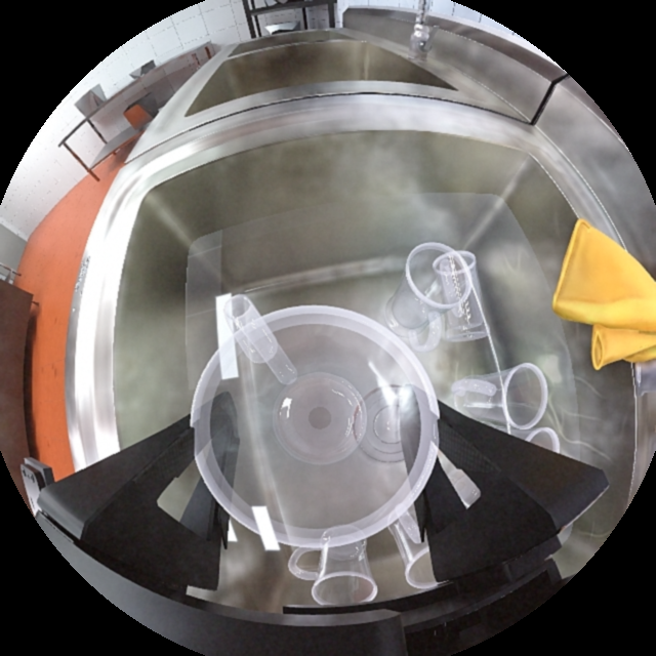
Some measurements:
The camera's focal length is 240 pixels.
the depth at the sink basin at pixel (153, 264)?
168 mm

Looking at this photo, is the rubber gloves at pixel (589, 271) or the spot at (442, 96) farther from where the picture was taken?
The spot at (442, 96)

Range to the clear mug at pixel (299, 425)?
160 mm

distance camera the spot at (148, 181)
155 mm

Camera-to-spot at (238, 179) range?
181 mm

